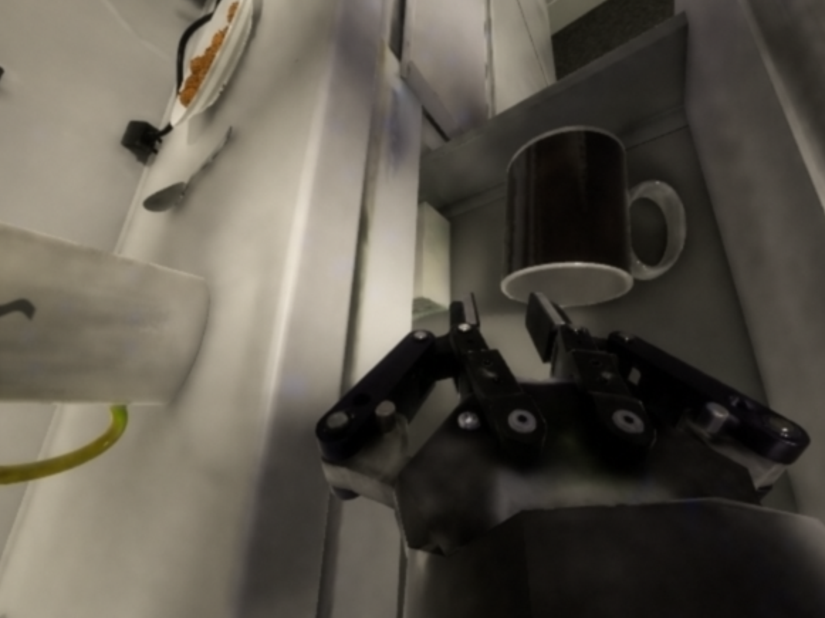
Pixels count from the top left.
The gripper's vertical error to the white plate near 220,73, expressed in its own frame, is 5.9 inches up.
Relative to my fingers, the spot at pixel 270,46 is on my left.
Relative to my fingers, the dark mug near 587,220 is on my right.
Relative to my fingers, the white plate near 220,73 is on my left.
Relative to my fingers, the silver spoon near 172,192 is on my left.
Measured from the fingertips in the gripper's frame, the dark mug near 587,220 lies 2.2 inches to the right, 1.7 inches up and 1.3 inches forward.
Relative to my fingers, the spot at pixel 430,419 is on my left.
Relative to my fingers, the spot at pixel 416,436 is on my left.
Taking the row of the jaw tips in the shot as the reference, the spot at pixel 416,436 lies below it.
